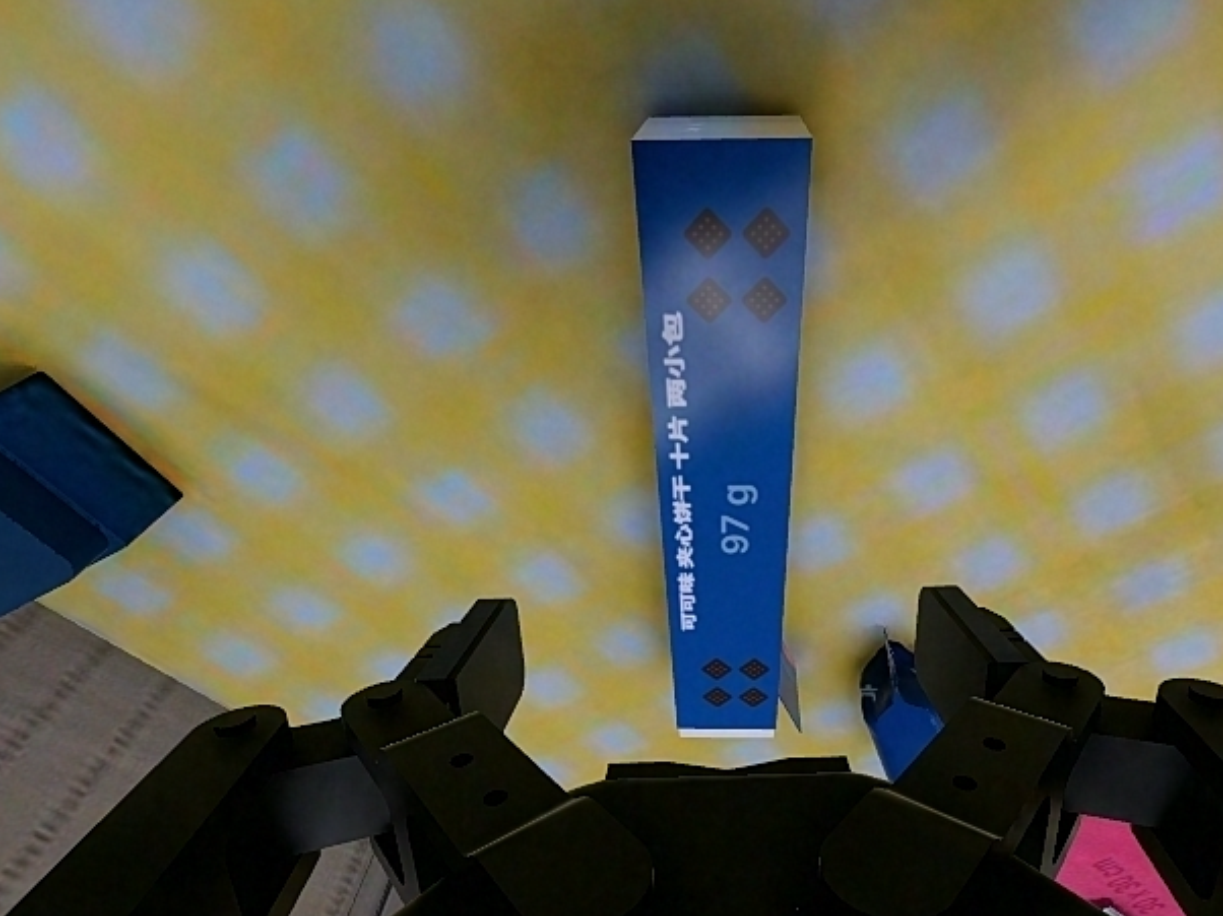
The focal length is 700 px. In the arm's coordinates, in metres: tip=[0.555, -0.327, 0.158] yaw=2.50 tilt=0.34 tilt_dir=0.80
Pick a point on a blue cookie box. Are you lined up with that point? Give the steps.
Blue cookie box: pixel (724, 553)
Where the gripper would land: (723, 428)
Gap right in the image ≈ 0.000 m
Gap up in the image ≈ -0.051 m
Image right, in the arm's axes = (cos(yaw), sin(yaw)) = (cos(2.50), sin(2.50)) = (-0.801, 0.598)
Image up, in the arm's axes = (-sin(yaw), cos(yaw)) = (-0.598, -0.801)
Move = gap right · image right + gap up · image up = 0.000 · (-0.801, 0.598) + (-0.051) · (-0.598, -0.801) = (0.030, 0.041) m
Goal = tip + move = (0.555, -0.327) + (0.030, 0.041) = (0.585, -0.286) m
Distance to move = √(0.030² + 0.041²) = 0.051 m
Lined up (within 0.02 m)? 0.051 ≥ 0.02, so no
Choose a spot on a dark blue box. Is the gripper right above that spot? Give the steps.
Dark blue box: pixel (78, 492)
Where the gripper would land: (723, 428)
Gap right in the image ≈ -0.246 m
Gap up in the image ≈ -0.034 m
Image right, in the arm's axes = (cos(yaw), sin(yaw)) = (cos(2.50), sin(2.50)) = (-0.801, 0.598)
Image up, in the arm's axes = (-sin(yaw), cos(yaw)) = (-0.598, -0.801)
Move = gap right · image right + gap up · image up = -0.246 · (-0.801, 0.598) + (-0.034) · (-0.598, -0.801) = (0.217, -0.120) m
Goal = tip + move = (0.555, -0.327) + (0.217, -0.120) = (0.772, -0.447) m
Distance to move = √(0.217² + (-0.120)²) = 0.248 m
Lined up (within 0.02 m)? 0.248 ≥ 0.02, so no
